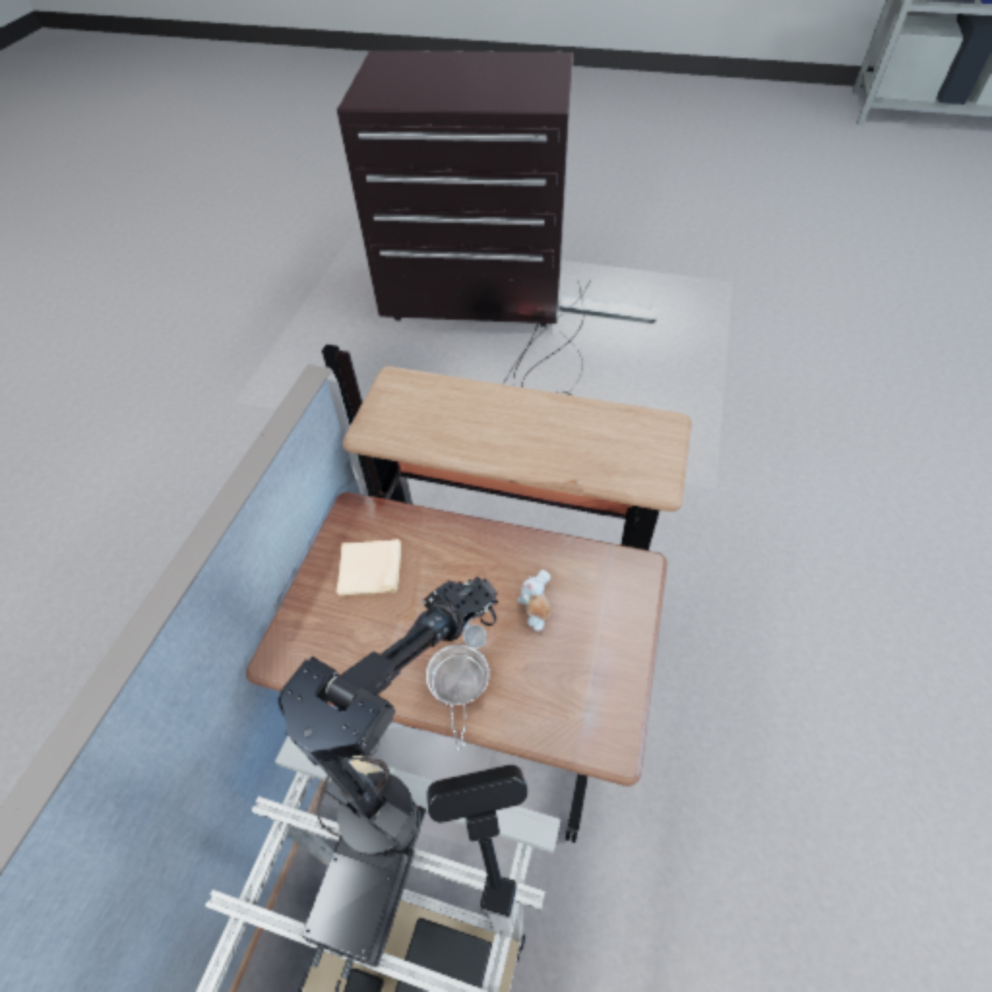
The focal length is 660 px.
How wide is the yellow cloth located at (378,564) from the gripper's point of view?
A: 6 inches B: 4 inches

B

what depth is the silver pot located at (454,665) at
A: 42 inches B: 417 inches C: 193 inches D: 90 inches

A

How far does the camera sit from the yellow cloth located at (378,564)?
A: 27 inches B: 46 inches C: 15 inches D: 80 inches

B

